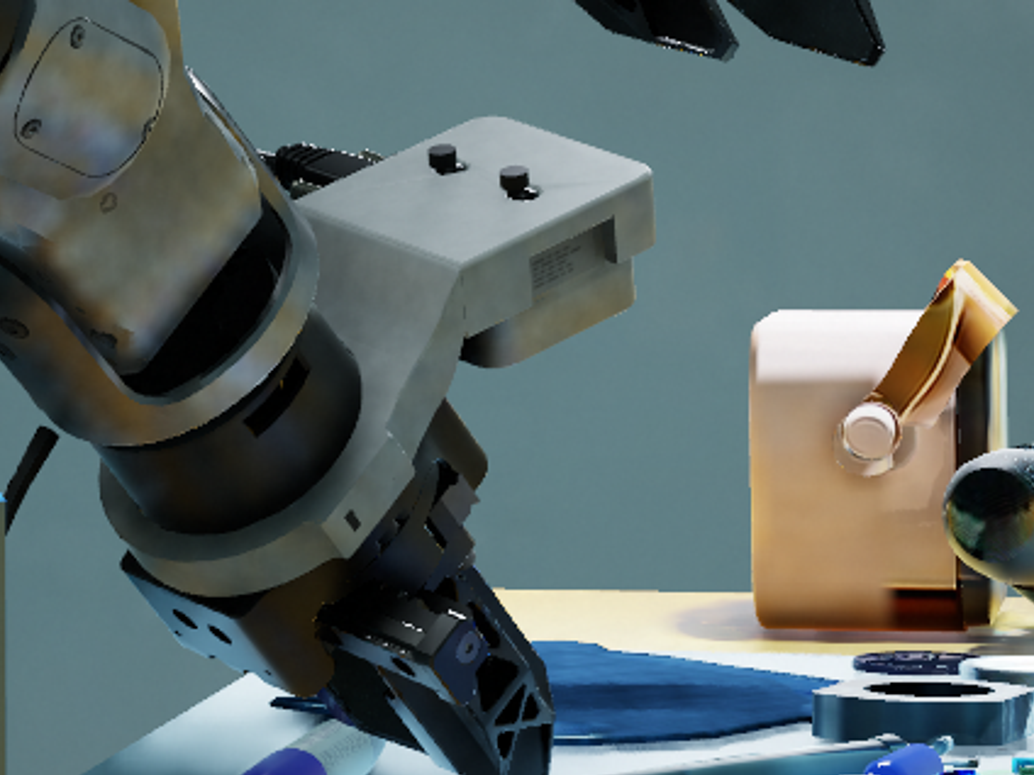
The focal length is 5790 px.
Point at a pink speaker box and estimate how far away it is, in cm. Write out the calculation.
Position in the image: (862, 525)
Opposite edges: (877, 631), (883, 312)
Span in the image = sqrt((883 - 877)^2 + (631 - 312)^2) = 319 px
Physical span ≈ 8.6 cm
Depth = focal length * physical span / span in the image = 5790 * 8.6 / 319 = 156.1 cm
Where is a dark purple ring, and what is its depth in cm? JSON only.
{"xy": [952, 661], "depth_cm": 147.2}
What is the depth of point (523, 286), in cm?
109.8
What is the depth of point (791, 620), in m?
1.556
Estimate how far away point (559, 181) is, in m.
1.116
